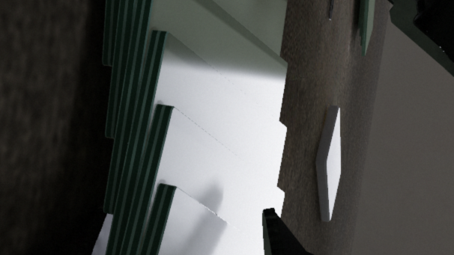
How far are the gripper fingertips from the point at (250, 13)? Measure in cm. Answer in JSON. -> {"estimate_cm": 10}
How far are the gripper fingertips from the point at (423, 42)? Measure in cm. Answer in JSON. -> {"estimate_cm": 10}
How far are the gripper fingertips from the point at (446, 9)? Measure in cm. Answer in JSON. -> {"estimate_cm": 11}
